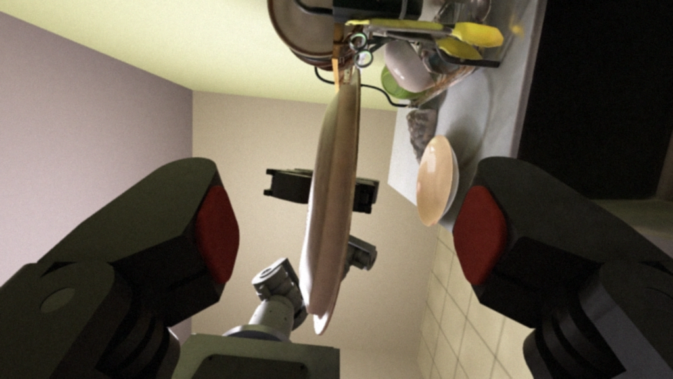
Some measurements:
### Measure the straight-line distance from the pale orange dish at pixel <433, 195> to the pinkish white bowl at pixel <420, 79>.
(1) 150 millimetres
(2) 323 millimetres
2

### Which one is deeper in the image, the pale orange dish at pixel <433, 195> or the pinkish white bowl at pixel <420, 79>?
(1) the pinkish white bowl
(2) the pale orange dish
2

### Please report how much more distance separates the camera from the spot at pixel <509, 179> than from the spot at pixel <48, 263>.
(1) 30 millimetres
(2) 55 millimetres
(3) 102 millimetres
1

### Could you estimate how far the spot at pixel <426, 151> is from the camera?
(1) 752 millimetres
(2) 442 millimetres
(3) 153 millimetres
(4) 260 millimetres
1

